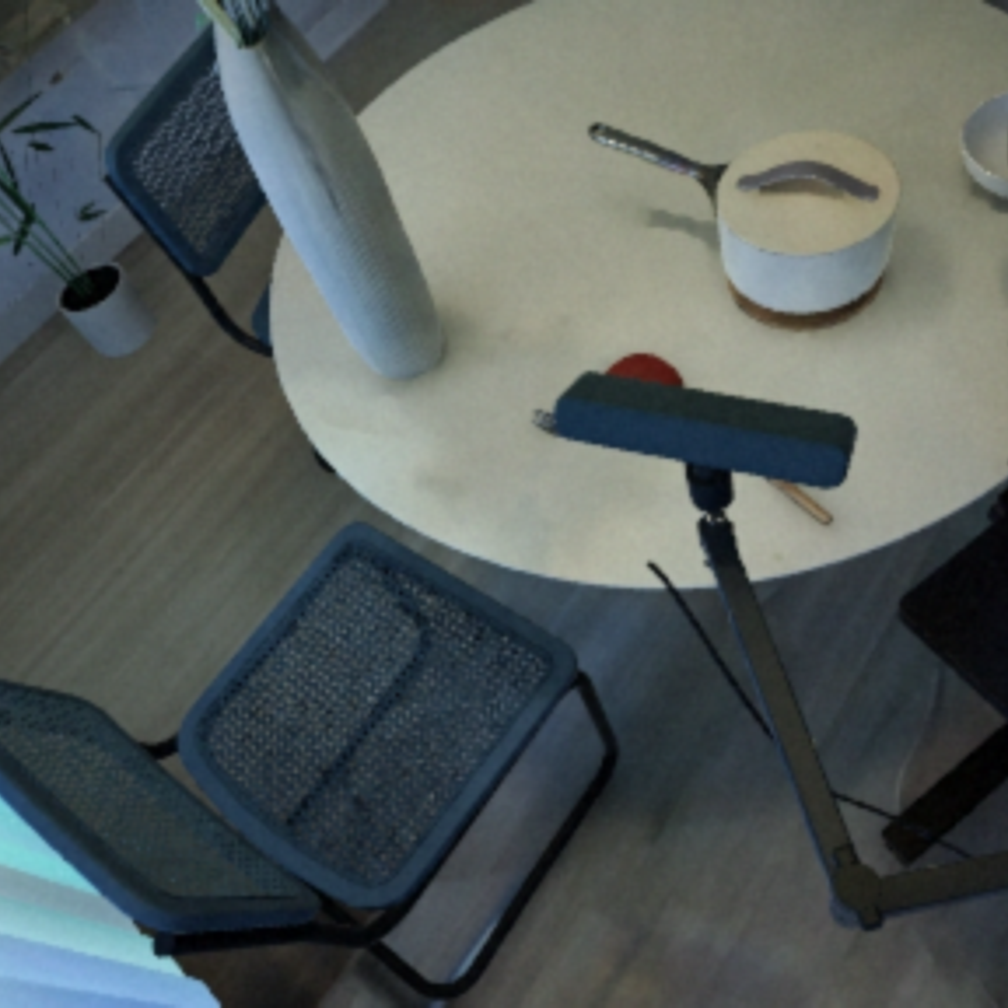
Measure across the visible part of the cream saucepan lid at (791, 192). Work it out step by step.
Physical span: about 20.2 cm
Edge pixels: (717, 192), (903, 192)
Apparent span = 903 - 717 = 186 px
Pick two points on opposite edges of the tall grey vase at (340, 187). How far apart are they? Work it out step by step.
Physical span: about 11.2 cm
Edge pixels: (280, 217), (379, 168)
Apparent span = sqrt((379 - 280)^2 + (217 - 168)^2) = 110 px
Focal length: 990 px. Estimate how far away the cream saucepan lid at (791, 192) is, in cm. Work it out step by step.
Distance from the camera = focal length * physical span / apparent span = 990 * 20.2 / 186 = 107.5 cm
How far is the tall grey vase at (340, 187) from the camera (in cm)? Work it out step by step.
Distance from the camera = focal length * physical span / apparent span = 990 * 11.2 / 110 = 100.8 cm
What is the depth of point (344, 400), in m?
1.23
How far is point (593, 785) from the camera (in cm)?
166.7
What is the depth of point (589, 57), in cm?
151.1
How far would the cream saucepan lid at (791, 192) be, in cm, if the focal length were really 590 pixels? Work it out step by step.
Distance from the camera = focal length * physical span / apparent span = 590 * 20.2 / 186 = 64.1 cm
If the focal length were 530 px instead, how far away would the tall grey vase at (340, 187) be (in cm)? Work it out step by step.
Distance from the camera = focal length * physical span / apparent span = 530 * 11.2 / 110 = 54.0 cm
